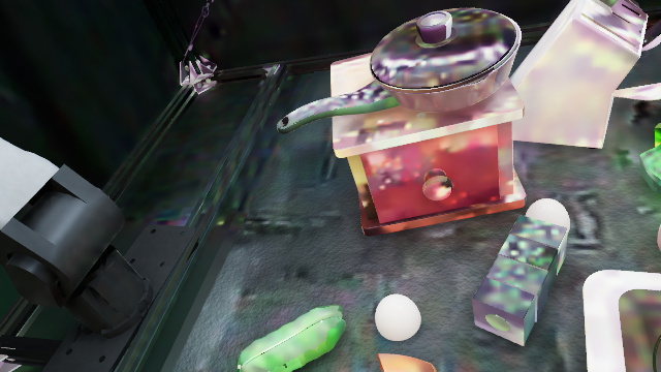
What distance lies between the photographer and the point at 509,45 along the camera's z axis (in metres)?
0.34

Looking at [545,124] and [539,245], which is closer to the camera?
[539,245]

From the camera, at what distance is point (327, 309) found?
372mm

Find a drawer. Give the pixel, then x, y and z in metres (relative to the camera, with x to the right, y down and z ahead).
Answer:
[465, 164], at (0.113, -0.018, 0.400)

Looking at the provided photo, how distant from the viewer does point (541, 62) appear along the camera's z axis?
0.42 m

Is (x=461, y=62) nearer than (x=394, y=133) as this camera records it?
Yes

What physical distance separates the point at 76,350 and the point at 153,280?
85mm

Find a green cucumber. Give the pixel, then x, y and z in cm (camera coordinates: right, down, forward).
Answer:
(287, 352), at (-3.2, 12.5, 35.6)

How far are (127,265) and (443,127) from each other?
302mm

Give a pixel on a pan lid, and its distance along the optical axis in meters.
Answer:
(429, 60), 0.351 meters

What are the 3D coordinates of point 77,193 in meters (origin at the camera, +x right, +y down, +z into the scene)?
(-0.191, 0.006, 0.360)

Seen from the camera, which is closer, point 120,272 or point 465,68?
point 465,68

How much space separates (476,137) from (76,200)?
12.33 inches

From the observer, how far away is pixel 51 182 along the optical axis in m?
0.35

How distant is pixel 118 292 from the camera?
409 millimetres

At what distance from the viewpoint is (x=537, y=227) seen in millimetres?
366

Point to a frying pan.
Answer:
(369, 100)

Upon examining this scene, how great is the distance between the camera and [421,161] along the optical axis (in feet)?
1.30

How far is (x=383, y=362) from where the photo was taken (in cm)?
32.4

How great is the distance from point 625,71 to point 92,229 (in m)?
0.44

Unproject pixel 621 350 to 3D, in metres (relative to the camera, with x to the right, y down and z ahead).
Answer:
(0.177, 0.100, 0.289)
